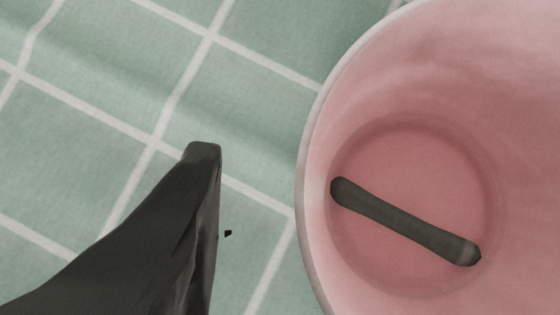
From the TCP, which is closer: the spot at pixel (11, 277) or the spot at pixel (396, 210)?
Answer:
The spot at pixel (396, 210)
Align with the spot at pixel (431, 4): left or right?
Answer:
Left
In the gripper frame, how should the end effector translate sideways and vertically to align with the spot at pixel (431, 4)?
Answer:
Left by 14 millimetres, up by 36 millimetres
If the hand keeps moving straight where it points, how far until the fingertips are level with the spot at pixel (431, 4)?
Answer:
7 millimetres
